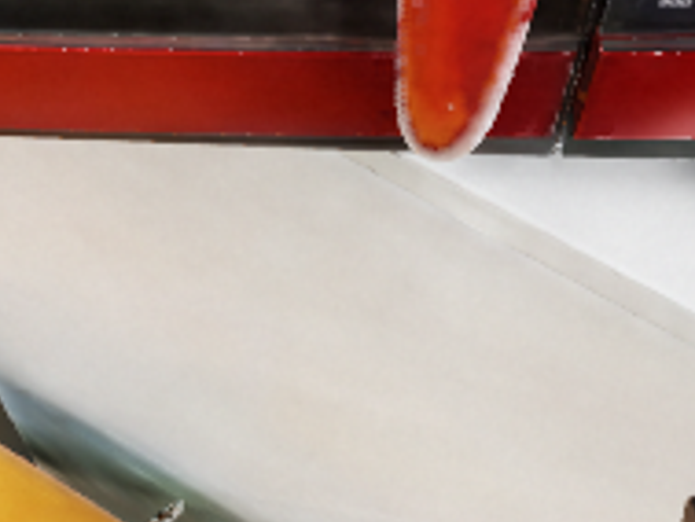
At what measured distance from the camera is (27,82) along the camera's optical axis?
13.27 inches

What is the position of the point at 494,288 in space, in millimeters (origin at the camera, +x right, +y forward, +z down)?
(46, 427, 9)

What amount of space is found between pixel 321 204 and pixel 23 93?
0.424 ft

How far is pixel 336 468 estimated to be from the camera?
26.71 inches

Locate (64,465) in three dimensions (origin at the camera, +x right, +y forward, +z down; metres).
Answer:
(-0.232, 1.092, 0.167)

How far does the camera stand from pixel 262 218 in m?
0.480

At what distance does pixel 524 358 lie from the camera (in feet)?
1.495

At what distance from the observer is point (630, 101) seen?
33.8 centimetres

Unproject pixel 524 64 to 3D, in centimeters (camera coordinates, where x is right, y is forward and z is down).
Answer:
(4.2, 32.6, -4.6)

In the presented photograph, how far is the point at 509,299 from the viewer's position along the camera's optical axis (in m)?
0.427

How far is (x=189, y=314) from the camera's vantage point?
0.609m

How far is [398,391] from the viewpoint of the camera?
1.784 ft

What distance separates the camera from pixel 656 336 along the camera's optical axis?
0.395 m
